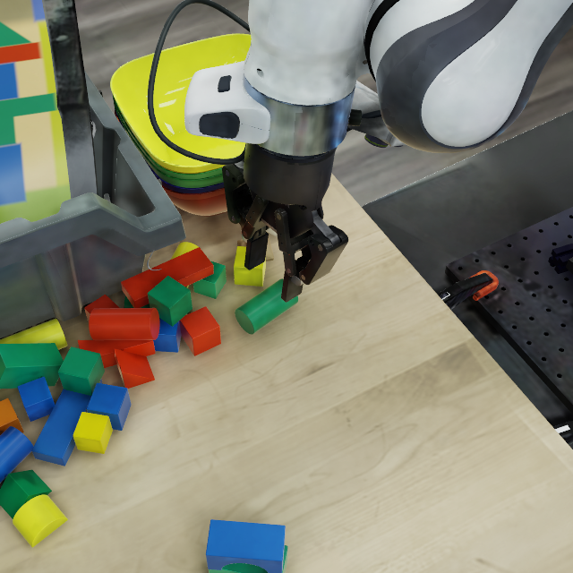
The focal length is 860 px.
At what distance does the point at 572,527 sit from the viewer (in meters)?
0.732

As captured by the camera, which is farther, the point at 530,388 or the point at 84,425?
the point at 530,388

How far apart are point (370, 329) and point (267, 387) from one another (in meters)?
0.124

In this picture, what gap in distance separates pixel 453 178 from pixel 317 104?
559 mm

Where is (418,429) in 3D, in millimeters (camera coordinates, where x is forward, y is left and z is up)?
(791, -122, -132)

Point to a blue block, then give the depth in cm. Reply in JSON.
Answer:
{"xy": [243, 543], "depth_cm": 65.7}

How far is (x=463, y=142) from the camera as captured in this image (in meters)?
0.570

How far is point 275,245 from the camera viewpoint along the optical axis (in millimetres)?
934

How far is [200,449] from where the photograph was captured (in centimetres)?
77.4

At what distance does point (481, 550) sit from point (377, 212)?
509mm

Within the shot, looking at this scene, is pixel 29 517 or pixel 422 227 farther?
pixel 422 227

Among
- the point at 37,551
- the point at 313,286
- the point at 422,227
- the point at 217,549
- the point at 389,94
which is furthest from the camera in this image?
the point at 422,227

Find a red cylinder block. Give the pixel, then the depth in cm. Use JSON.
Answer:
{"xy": [145, 320], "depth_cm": 79.2}

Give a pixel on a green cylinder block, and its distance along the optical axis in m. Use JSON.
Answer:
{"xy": [266, 304], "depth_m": 0.845}

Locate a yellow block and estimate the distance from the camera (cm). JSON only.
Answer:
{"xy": [34, 517], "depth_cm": 71.4}

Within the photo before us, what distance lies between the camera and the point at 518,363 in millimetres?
968

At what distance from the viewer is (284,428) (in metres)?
0.790

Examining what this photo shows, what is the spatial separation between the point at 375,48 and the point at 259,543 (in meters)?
0.377

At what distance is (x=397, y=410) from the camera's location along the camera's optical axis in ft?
2.637

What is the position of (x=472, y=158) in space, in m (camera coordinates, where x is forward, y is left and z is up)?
(1.184, -0.257, 0.177)

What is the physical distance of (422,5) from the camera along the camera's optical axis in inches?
22.26

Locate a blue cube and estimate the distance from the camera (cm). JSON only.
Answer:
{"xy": [114, 406], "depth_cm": 76.7}

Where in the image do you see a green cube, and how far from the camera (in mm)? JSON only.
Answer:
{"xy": [81, 379], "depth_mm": 771}
